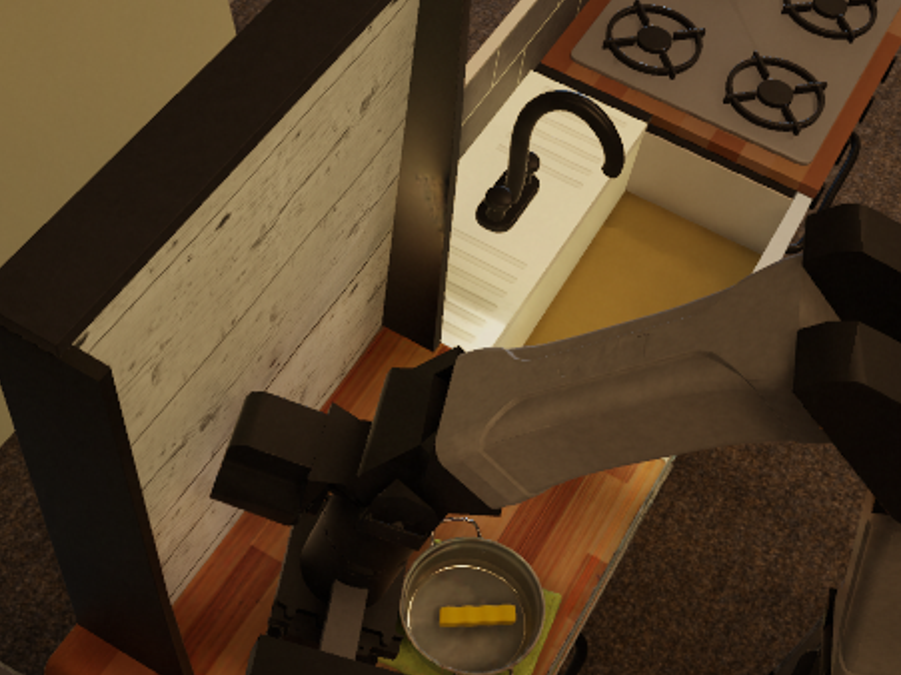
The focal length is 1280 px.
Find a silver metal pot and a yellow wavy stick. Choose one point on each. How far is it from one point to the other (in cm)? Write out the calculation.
Silver metal pot: pixel (466, 570), depth ~ 89.5 cm
Yellow wavy stick: pixel (454, 620), depth ~ 86.2 cm
Difference in the image plane ~ 3.1 cm
Depth difference = 89.5 - 86.2 = 3.3 cm
Distance = sqrt(difference in the image plane**2 + depth difference**2) = sqrt(3.1**2 + 3.3**2) = 4.5 cm
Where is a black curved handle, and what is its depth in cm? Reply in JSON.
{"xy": [582, 648], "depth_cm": 116.1}
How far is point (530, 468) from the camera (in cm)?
59.8
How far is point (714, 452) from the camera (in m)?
1.60
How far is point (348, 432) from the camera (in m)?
0.68
